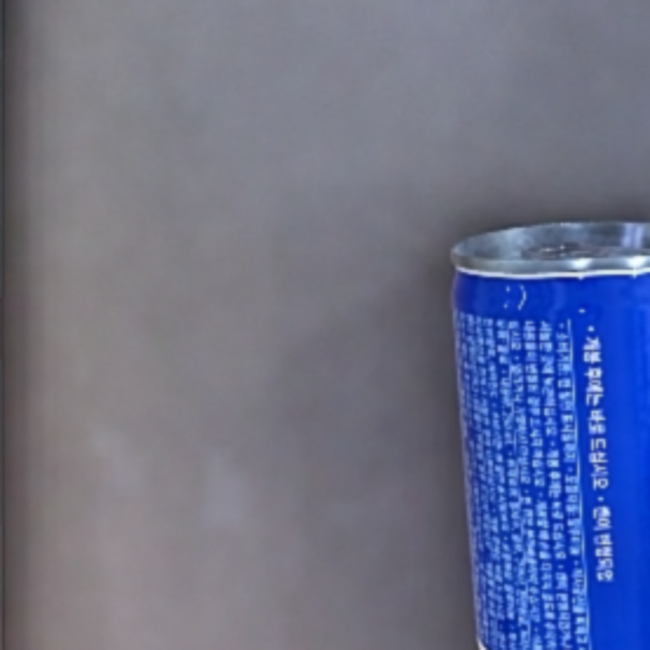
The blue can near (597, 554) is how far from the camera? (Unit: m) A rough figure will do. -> About 0.24 m.
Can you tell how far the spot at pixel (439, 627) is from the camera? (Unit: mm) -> About 306 mm.
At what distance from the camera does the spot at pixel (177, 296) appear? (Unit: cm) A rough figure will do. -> About 29 cm.
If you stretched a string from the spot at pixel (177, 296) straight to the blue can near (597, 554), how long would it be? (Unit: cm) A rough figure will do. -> About 11 cm.
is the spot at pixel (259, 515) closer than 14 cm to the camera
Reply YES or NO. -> NO.
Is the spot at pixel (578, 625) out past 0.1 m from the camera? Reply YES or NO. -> YES.
